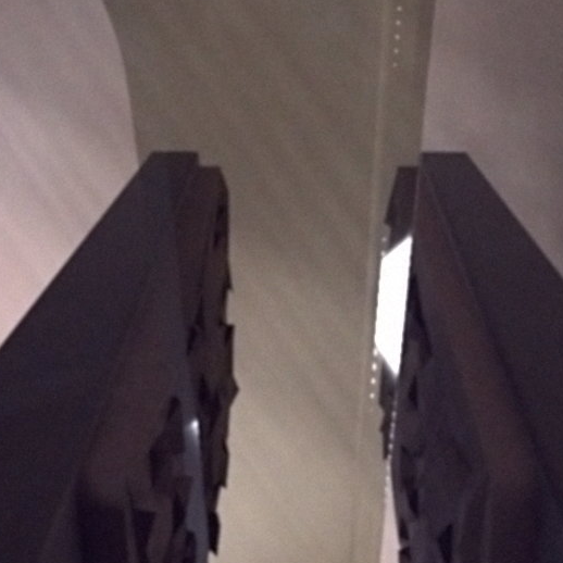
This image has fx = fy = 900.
Prompt: Need the closer of point (40, 27) and point (550, 105) to the camera.
Response: Point (550, 105)

Prompt: Estimate how far from the lens point (458, 244) is.
Response: 5.7 centimeters

Prompt: As seen in the photo, which lies farther from the camera: point (478, 149) or point (21, 4)?
Response: Point (21, 4)

Prompt: Along the viewing direction, how far away is point (96, 177)?
Response: 17.4 centimeters

Prompt: Can you estimate how far point (96, 177) is from point (478, 149)?
Response: 9.5 centimeters

Prompt: how far away is point (441, 214) from the camera in this shot
Response: 6.3 centimeters

Prompt: From point (550, 105), how far is point (441, 214)?
Response: 3.3 centimeters

